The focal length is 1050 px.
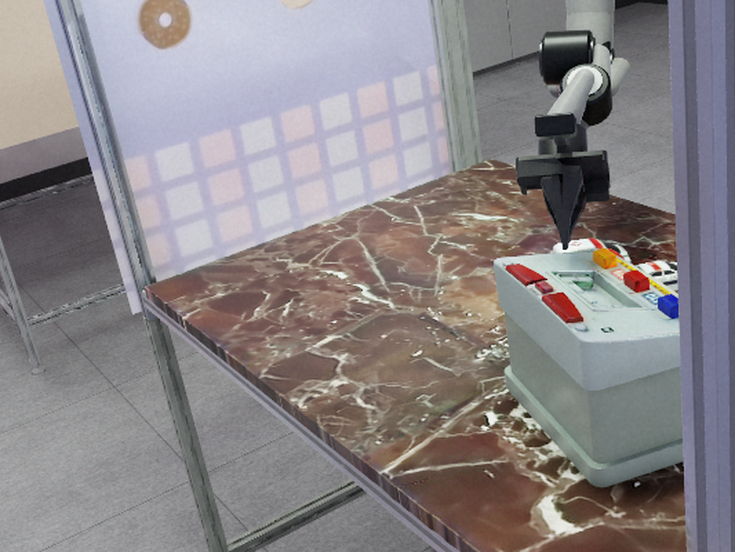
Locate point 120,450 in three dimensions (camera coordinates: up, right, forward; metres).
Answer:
(-0.444, -0.628, 2.692)

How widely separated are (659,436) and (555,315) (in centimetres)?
16.5

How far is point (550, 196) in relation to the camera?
3.778 feet

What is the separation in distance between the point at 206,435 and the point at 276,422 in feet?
0.596

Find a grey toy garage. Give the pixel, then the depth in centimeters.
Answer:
(599, 369), 99.1 centimeters

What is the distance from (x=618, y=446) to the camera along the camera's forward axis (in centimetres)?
103.8

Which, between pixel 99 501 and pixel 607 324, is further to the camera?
pixel 99 501

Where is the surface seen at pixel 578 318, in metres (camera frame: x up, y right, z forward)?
(-0.041, 0.204, 1.013)

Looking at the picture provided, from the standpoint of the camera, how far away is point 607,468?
1.034 meters

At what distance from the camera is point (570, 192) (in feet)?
3.762

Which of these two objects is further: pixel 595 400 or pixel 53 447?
pixel 53 447

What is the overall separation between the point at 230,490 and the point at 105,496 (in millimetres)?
313

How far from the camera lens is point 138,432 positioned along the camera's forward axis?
2.758 metres

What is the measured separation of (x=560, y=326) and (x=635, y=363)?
0.261ft

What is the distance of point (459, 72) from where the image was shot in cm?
195.2

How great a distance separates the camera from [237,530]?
231.1 centimetres

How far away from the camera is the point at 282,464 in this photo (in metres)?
2.516
